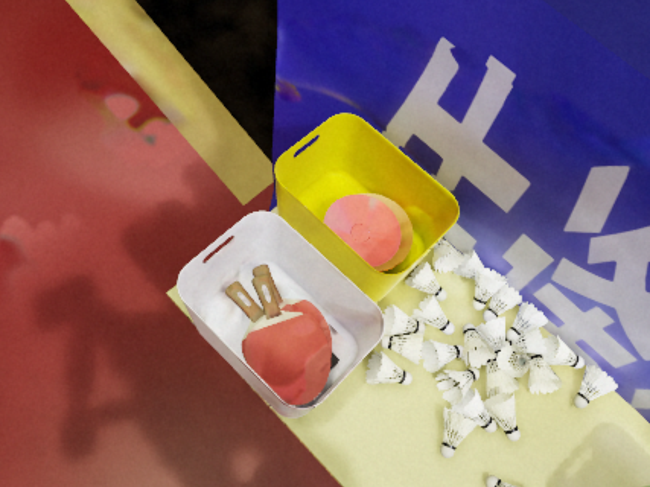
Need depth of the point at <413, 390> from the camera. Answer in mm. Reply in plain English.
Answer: Depth: 1122 mm.
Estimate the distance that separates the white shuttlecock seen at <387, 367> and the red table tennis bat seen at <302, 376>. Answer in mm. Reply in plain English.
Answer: I'd say 168 mm.
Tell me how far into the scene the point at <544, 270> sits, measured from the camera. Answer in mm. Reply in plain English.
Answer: It's 1086 mm away.
